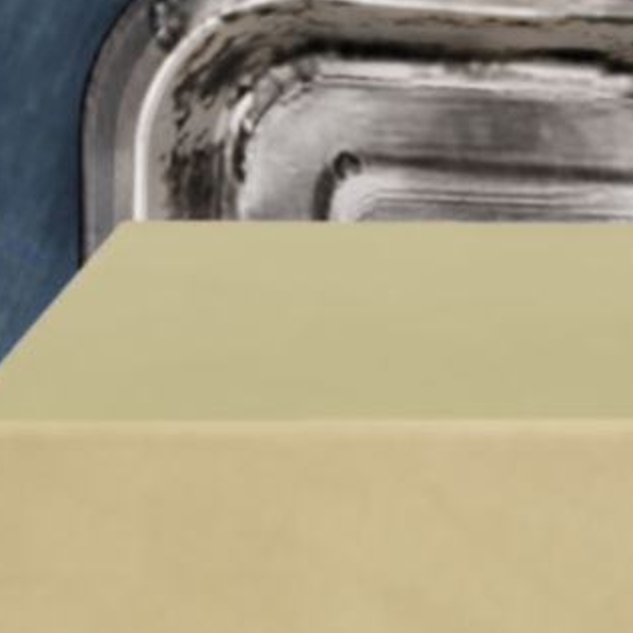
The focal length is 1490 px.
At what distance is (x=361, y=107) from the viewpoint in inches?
10.39

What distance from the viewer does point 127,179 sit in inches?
9.89

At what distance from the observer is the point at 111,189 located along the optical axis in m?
0.252

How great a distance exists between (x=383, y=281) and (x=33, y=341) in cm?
3.6

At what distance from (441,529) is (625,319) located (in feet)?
0.107

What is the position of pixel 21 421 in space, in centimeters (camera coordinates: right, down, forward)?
(-2.1, 0.8, 10.9)

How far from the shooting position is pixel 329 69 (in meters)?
0.263

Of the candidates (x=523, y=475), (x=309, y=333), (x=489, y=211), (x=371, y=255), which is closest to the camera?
(x=523, y=475)

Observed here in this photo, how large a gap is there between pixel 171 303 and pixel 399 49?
0.132 meters

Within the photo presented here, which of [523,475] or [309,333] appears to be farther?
[309,333]

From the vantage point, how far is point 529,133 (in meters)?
0.263

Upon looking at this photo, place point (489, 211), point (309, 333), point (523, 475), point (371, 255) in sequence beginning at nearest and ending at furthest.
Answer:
point (523, 475), point (309, 333), point (371, 255), point (489, 211)

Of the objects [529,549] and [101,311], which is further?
[101,311]

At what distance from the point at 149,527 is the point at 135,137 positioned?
14.7 cm

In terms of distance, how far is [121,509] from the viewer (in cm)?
11.0

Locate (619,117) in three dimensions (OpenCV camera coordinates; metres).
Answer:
(0.054, -0.035, 0.261)

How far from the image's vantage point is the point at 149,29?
9.59 inches

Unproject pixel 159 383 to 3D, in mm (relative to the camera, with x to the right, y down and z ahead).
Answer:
(-12, 5, 117)

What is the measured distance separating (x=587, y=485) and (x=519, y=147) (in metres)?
0.163

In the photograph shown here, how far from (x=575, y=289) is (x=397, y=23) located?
115 millimetres

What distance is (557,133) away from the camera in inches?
10.34

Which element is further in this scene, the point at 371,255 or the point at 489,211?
the point at 489,211

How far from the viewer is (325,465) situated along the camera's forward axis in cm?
10.8
